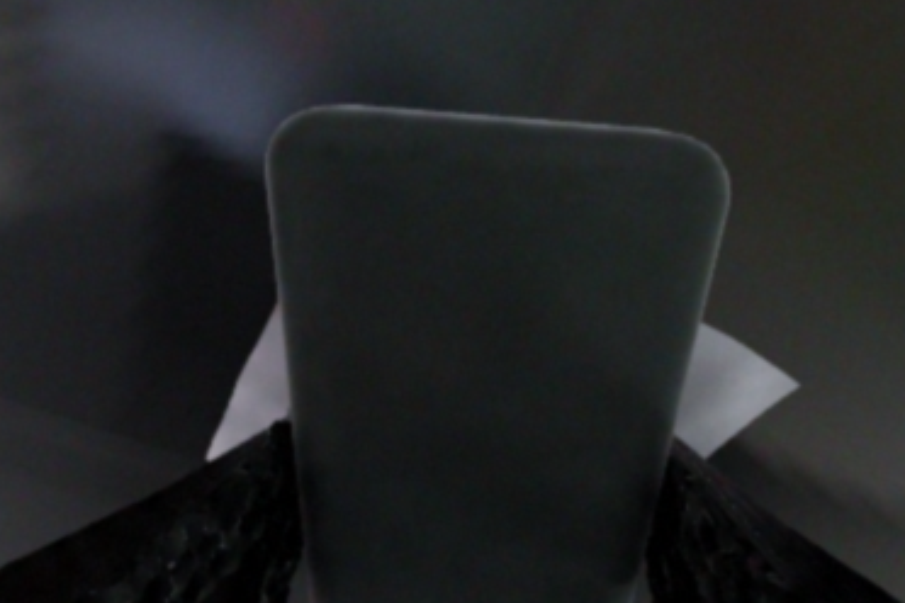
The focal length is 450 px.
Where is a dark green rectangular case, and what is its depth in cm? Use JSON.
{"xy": [443, 397], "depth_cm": 6.9}
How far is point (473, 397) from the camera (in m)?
0.069
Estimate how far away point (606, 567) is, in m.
0.080
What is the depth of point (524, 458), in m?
0.072
